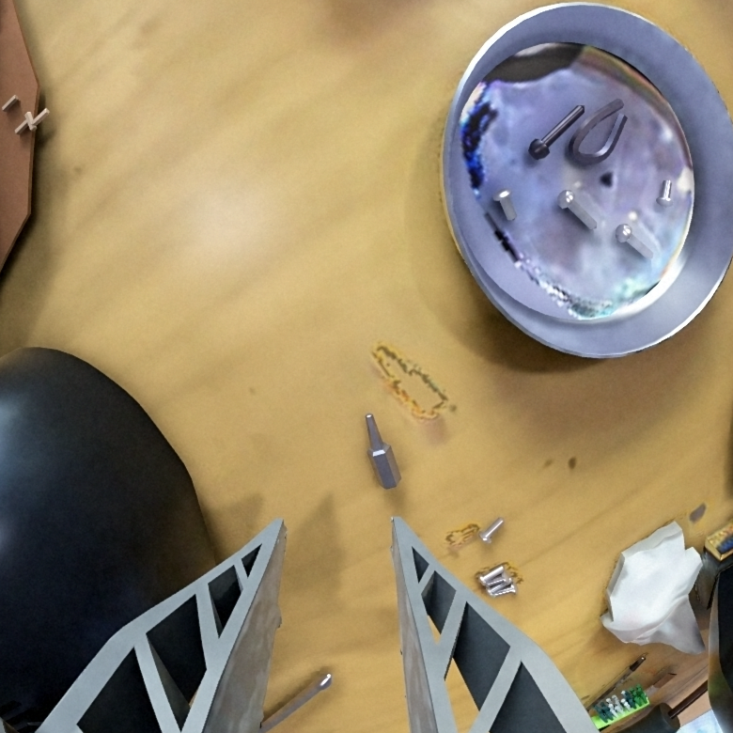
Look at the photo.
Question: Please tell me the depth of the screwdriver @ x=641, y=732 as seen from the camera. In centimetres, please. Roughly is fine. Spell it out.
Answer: twenty-one centimetres

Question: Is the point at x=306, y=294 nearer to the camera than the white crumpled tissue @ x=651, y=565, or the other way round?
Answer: the point at x=306, y=294

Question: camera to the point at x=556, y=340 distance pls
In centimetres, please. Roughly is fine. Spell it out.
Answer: ten centimetres

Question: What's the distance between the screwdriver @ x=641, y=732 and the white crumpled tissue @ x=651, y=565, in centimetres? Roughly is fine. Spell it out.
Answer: twenty-one centimetres

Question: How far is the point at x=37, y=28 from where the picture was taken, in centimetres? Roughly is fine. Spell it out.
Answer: eight centimetres

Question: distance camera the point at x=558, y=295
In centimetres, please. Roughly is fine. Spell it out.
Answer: twelve centimetres

